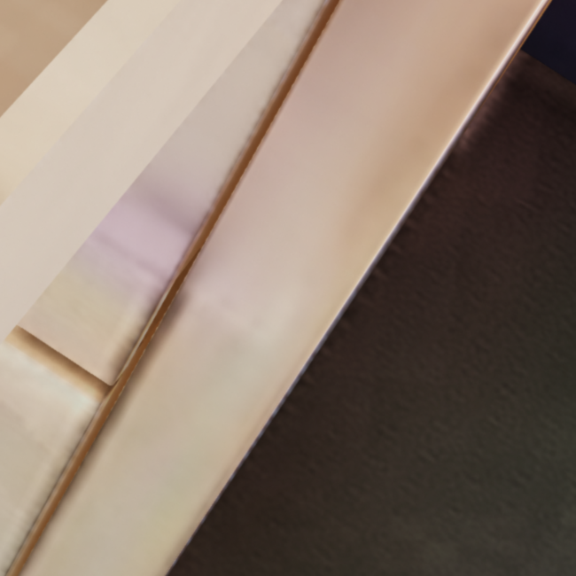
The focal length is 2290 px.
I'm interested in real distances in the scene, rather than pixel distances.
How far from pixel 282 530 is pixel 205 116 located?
0.559 meters

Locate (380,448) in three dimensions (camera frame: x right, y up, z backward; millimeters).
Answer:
(52, -90, -1286)

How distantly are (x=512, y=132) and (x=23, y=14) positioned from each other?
0.975 meters

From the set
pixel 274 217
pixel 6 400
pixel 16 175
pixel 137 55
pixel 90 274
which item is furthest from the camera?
pixel 6 400

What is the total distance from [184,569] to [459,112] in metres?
0.584

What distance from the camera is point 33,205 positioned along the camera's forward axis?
16.09 inches

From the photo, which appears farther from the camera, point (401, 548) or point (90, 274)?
point (401, 548)

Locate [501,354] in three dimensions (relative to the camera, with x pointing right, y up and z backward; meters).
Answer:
(0.127, -0.039, -1.362)

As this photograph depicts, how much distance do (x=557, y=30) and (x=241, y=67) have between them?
33.70 inches

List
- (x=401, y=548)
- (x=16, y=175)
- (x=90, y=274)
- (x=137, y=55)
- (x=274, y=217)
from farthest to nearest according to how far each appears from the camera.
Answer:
1. (x=401, y=548)
2. (x=90, y=274)
3. (x=274, y=217)
4. (x=137, y=55)
5. (x=16, y=175)

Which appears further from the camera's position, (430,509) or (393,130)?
(430,509)

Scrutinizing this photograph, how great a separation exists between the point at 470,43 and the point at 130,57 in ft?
0.784

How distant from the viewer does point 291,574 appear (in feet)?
3.980

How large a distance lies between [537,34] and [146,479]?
2.532 feet

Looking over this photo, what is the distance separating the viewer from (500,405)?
4.389 feet

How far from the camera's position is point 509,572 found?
1.267 metres

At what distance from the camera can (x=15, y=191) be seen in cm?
38.3

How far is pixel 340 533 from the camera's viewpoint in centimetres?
124.1

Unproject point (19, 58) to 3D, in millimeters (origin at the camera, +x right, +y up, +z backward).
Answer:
(-61, 52, -521)

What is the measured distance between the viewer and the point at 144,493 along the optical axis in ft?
2.694

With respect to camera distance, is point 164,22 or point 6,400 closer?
point 164,22

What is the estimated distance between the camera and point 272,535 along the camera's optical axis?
122.4 cm

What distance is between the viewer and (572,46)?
4.962 feet
